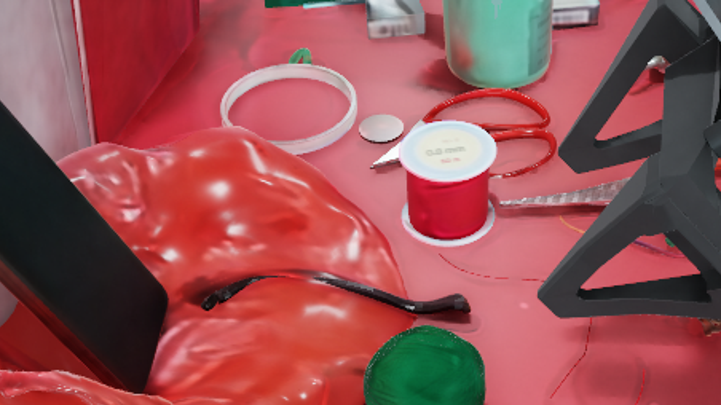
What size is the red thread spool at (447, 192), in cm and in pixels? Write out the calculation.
Real size ~ 6.8 cm
Endpoints: (447, 121), (447, 247)
Size in the image = 247 - 121 = 126 px
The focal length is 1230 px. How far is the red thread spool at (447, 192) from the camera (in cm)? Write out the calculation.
Depth = focal length * real size / size in the image = 1230 * 6.8 / 126 = 66.4 cm
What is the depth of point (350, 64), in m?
0.792
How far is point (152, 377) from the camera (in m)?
0.610
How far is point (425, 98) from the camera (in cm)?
76.1
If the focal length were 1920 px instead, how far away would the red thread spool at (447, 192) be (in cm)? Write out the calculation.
Depth = focal length * real size / size in the image = 1920 * 6.8 / 126 = 103.6 cm
